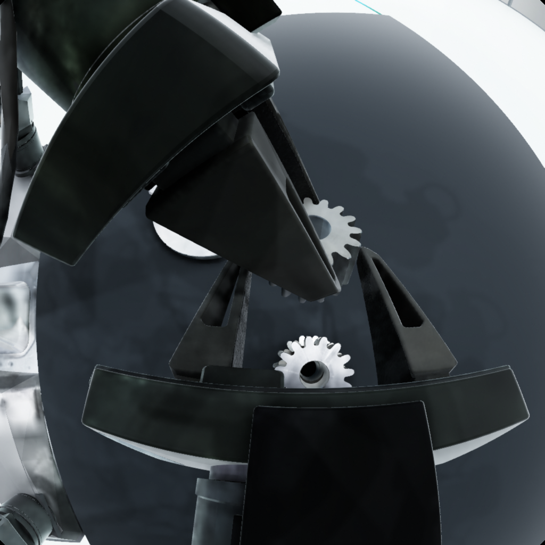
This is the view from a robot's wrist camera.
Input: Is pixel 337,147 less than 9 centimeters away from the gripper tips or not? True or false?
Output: False
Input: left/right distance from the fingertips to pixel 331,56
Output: Right: 6.6 centimeters
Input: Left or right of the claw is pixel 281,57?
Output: Left
